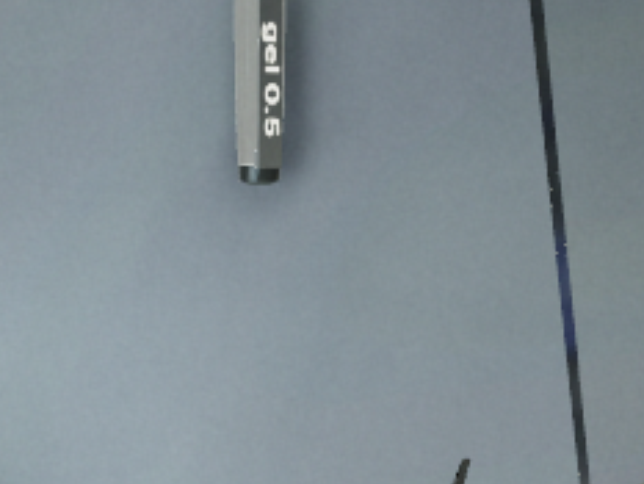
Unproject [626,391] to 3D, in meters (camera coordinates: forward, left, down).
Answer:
(0.258, -0.073, 0.036)

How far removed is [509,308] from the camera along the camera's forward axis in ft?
0.834

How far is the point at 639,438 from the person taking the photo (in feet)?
0.850

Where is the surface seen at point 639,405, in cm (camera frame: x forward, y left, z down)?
(25.8, -7.7, 4.0)

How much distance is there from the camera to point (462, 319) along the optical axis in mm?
254

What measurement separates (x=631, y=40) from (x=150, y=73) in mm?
110

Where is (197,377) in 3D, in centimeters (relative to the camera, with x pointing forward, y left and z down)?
(25.2, 3.0, 3.3)

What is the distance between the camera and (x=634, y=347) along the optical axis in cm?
25.7

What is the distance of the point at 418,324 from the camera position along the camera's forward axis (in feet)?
0.832

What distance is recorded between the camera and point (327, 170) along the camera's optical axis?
24.9 centimetres

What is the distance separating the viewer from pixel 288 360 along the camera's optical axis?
0.830 ft

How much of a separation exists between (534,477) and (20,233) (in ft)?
0.450

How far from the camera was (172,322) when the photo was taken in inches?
9.86

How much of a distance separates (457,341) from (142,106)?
9.2 cm

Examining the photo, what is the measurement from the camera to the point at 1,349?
0.249 metres
